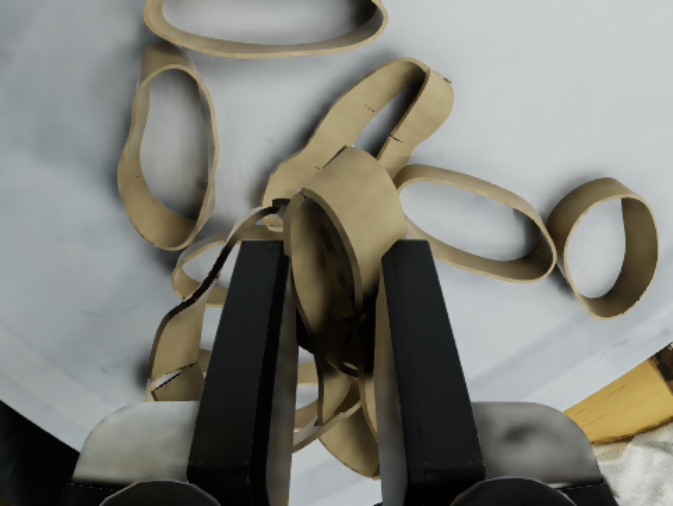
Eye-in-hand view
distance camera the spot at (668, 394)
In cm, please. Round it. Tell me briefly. Around 44 cm.
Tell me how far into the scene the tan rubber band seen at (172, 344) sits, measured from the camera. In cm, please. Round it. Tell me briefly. Close to 9 cm.
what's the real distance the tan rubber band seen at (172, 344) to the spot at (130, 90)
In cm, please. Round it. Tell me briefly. 8 cm or so.
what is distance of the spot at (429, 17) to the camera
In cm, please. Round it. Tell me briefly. Looks like 12 cm.
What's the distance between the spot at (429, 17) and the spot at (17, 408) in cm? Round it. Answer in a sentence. The distance is about 22 cm.
